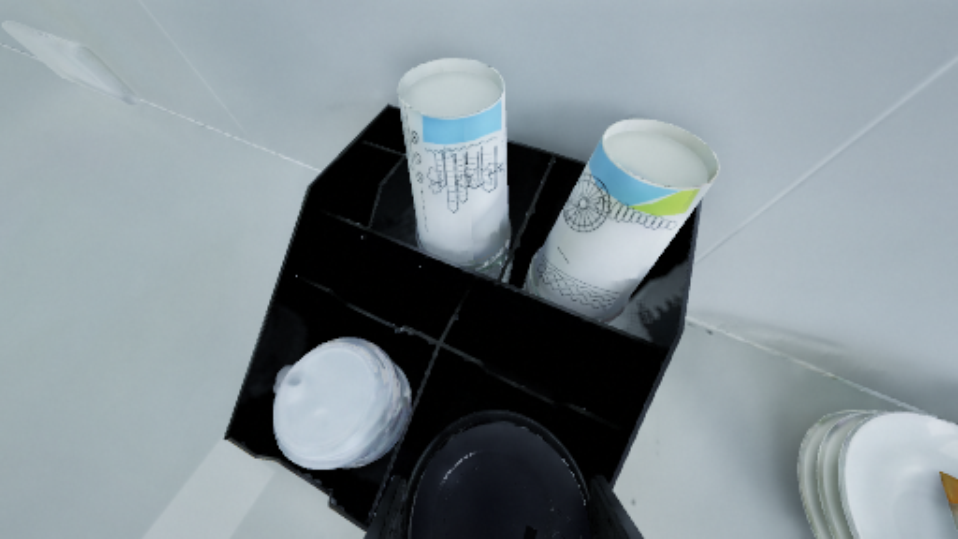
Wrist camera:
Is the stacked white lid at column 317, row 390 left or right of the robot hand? left
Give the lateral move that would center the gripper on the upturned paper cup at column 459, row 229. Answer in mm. left by 23
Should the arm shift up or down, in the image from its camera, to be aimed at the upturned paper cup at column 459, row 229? up
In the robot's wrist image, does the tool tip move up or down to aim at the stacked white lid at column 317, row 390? up
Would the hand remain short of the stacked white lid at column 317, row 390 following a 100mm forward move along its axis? no
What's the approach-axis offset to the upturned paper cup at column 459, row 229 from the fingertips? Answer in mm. 74
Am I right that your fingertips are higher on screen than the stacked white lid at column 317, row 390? no
